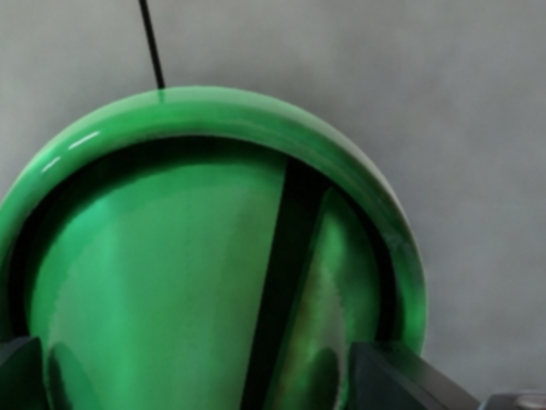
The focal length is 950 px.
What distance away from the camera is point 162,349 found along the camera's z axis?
0.110m

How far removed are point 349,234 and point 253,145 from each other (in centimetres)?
1.9

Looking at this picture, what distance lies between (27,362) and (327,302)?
4.0 cm

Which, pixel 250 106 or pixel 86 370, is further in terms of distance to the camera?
pixel 250 106

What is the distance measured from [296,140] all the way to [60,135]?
0.036 m

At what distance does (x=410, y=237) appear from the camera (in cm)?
14.1

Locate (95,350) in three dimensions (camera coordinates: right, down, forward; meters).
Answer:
(-0.021, 0.018, 0.115)

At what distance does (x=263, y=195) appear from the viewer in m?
0.131

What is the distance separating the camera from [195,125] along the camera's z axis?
13.2 cm

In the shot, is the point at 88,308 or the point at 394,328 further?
the point at 394,328

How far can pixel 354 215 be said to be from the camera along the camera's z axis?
14.6 centimetres

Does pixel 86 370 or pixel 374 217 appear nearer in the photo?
pixel 86 370

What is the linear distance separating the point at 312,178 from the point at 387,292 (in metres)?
0.023

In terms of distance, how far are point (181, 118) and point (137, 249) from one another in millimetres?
20

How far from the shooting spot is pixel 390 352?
120 mm

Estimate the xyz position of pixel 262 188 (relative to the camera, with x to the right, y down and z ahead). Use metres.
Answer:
(-0.001, -0.002, 0.132)

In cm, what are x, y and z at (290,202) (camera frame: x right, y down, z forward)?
(0.3, 0.0, 13.9)

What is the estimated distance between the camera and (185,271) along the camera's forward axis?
0.119 meters

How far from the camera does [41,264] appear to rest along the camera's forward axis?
5.48 inches

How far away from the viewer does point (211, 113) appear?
13.2 cm

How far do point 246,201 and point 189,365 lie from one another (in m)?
0.029
